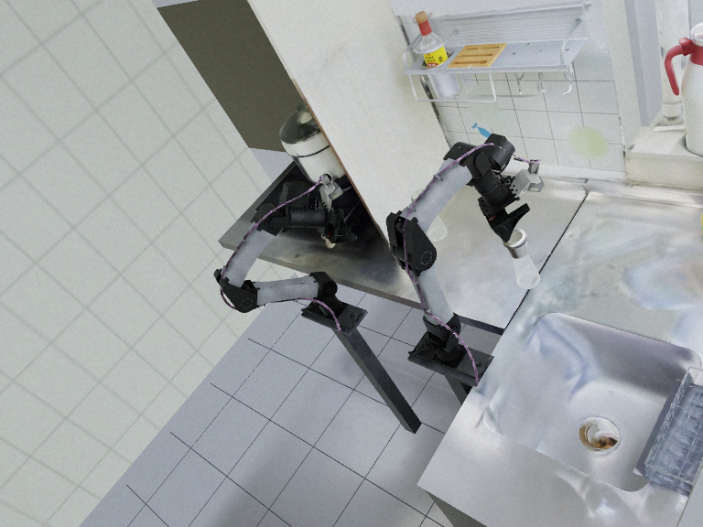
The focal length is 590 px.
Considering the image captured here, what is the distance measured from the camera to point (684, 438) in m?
1.207

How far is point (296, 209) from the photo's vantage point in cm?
165.6

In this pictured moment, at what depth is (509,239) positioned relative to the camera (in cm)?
148.8

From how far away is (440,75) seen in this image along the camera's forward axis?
5.487 feet

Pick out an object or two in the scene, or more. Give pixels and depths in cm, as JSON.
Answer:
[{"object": "glass bottle", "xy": [428, 38], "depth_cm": 162.2}, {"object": "grey wall rack", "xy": [559, 27], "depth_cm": 144.5}, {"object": "slotted wooden board", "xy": [477, 58], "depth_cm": 157.1}]

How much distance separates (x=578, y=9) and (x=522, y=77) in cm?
22.6

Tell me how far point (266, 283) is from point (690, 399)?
110.9 cm

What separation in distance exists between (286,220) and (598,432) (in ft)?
3.270

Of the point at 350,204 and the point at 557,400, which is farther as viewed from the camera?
the point at 350,204

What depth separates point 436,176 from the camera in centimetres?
132.7

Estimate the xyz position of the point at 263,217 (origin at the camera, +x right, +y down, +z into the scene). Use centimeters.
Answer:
(-24.1, -12.6, 161.3)

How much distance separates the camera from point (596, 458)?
1.450m

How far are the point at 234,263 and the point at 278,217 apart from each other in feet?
0.585

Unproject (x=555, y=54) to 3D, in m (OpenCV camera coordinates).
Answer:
(0.496, -0.509, 1.442)

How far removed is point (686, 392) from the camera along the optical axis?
49.90 inches

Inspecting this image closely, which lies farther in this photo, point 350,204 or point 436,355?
point 350,204

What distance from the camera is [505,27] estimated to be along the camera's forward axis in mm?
1539

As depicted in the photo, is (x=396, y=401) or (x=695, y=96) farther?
(x=396, y=401)
